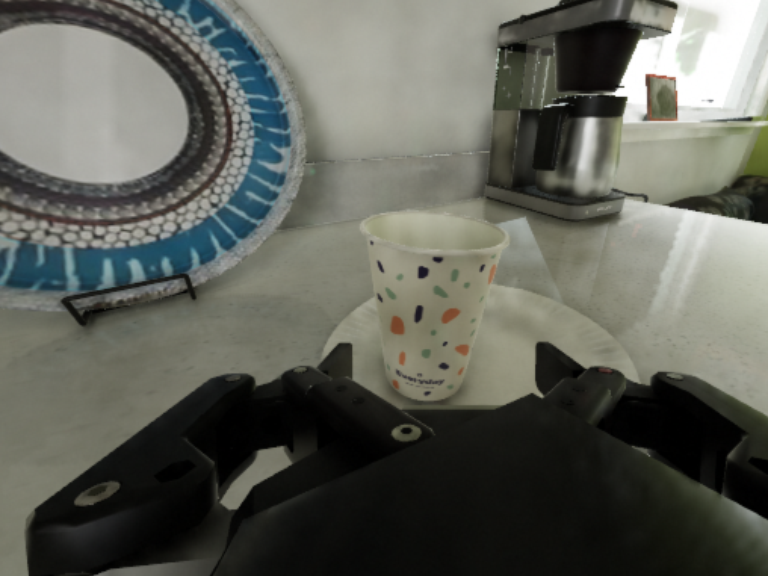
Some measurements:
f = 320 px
Question: Which way, and how far, should the hand shift sideways to be centered on the plate stand at x=71, y=310?
[A] left 320 millimeters
[B] right 320 millimeters
Answer: [A]

Question: In the gripper's camera frame: up or down to point at the surface at x=440, y=297?
[A] down
[B] up
Answer: [B]

Question: How much approach distance remains between the fingertips and the plate stand at x=71, y=310?
[A] 119 millimeters
[B] 174 millimeters
Answer: [A]

